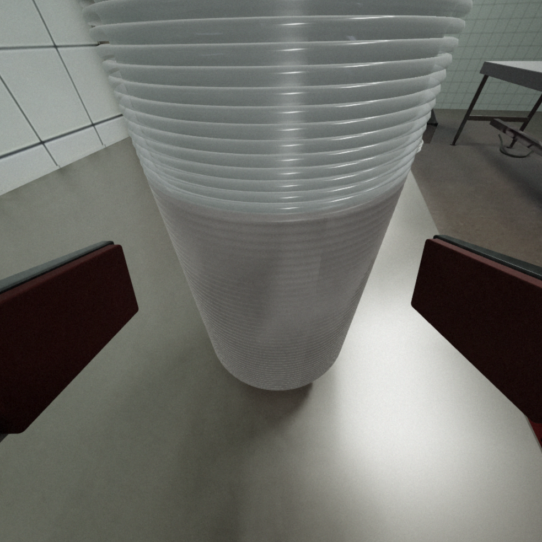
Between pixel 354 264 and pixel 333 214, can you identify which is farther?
pixel 354 264

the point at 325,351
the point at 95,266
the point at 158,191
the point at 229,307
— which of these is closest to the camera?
the point at 95,266

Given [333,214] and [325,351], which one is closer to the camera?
[333,214]

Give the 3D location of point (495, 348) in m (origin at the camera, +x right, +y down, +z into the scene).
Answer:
(0.047, 0.016, 0.049)

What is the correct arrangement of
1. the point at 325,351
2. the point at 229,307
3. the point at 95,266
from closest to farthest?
1. the point at 95,266
2. the point at 229,307
3. the point at 325,351

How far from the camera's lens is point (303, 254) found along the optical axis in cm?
7.6

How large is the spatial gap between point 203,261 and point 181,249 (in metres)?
0.013

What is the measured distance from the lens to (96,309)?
0.202 feet

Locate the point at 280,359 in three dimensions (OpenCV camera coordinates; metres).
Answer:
(0.005, 0.048, 0.128)

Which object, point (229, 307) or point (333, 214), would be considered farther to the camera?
point (229, 307)

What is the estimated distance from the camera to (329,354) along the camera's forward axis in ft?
0.477

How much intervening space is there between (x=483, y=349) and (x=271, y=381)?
12.1 centimetres

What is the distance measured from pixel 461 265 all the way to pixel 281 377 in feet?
0.385

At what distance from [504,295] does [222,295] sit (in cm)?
8.4

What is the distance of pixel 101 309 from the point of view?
0.063 meters

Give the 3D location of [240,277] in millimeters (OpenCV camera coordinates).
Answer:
(-11, 2, 86)

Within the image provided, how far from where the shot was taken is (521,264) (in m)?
0.048

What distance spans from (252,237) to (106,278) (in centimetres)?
4.1

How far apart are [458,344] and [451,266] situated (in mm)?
20

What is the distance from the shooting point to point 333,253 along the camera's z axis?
0.262 ft

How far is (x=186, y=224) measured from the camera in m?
0.078

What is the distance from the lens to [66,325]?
5.3cm

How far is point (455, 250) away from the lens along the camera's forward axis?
0.060m
